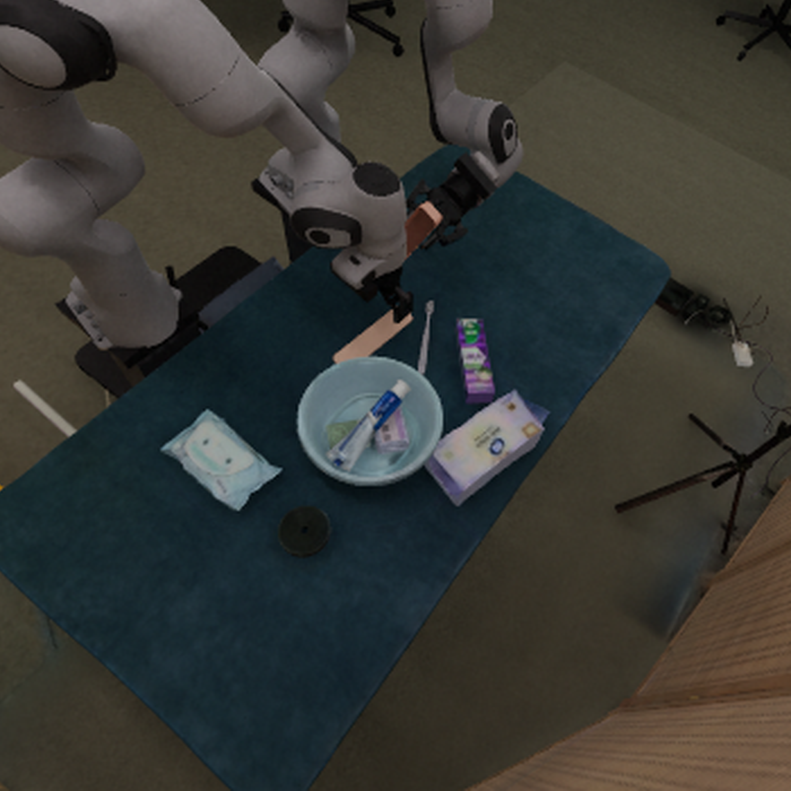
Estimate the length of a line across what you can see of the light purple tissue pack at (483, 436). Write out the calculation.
Real span: about 10.8 cm
Edge pixels: (470, 418), (506, 465)
Apparent span = sqrt((506 - 470)^2 + (465 - 418)^2) = 59 px
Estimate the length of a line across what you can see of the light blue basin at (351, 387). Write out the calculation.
Real span: about 25.9 cm
Edge pixels: (296, 421), (442, 421)
Apparent span = 442 - 296 = 146 px
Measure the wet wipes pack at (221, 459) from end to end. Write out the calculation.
Real span: about 17.5 cm
Edge pixels: (185, 429), (257, 490)
Apparent span = sqrt((257 - 185)^2 + (490 - 429)^2) = 94 px
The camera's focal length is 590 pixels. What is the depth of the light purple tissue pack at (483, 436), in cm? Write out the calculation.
Distance = focal length * real span / apparent span = 590 * 10.8 / 59 = 108.0 cm
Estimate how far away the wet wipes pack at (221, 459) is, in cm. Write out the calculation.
Distance = focal length * real span / apparent span = 590 * 17.5 / 94 = 109.8 cm
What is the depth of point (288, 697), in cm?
90.9
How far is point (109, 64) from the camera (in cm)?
64.3
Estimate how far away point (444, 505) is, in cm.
109.8
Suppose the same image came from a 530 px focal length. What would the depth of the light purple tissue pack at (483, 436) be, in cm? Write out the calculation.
Distance = focal length * real span / apparent span = 530 * 10.8 / 59 = 97.0 cm
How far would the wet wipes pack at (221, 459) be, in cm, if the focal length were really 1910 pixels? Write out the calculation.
Distance = focal length * real span / apparent span = 1910 * 17.5 / 94 = 355.6 cm
